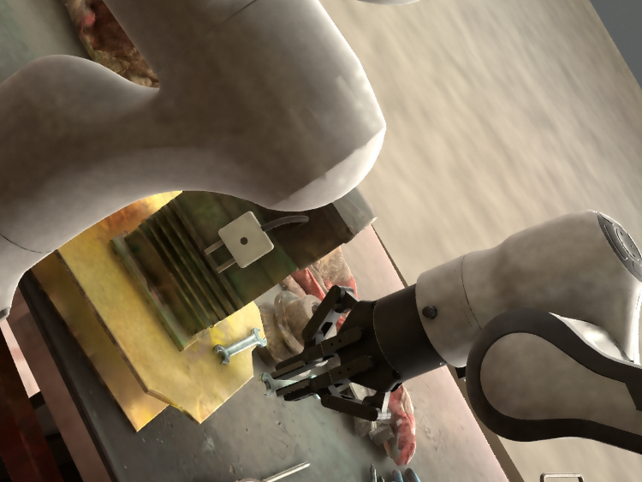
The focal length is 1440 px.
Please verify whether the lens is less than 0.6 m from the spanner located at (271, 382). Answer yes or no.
no
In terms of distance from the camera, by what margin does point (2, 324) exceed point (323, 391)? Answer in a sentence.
Measured from the camera, point (2, 324) sits behind point (323, 391) by 1.56 m.
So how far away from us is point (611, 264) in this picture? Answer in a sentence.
Point (611, 264) has a depth from the camera of 1.13 m.
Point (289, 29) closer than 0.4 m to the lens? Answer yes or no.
no
